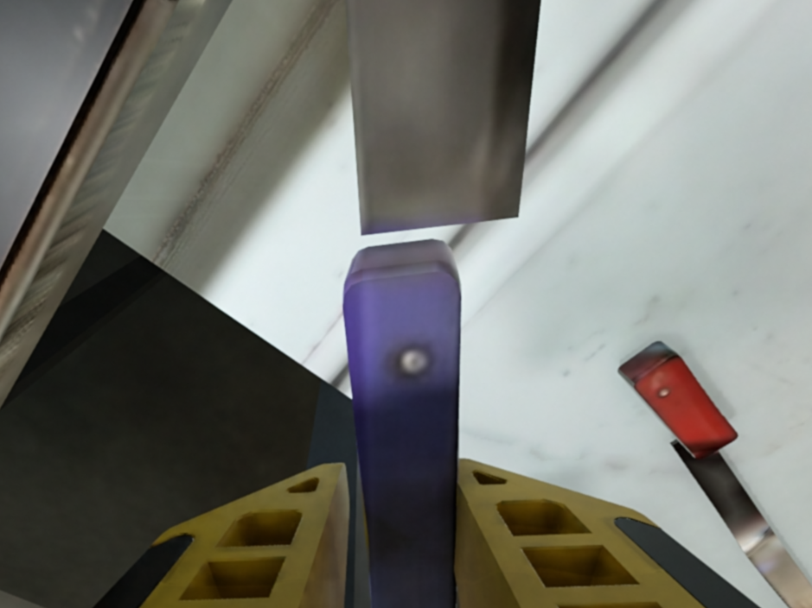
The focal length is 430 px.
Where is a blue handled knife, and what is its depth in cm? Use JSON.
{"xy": [442, 26], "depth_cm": 5.5}
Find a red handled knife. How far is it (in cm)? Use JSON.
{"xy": [671, 377], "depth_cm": 22.2}
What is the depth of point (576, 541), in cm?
6.0
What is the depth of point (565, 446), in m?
0.272
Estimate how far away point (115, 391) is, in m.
1.205
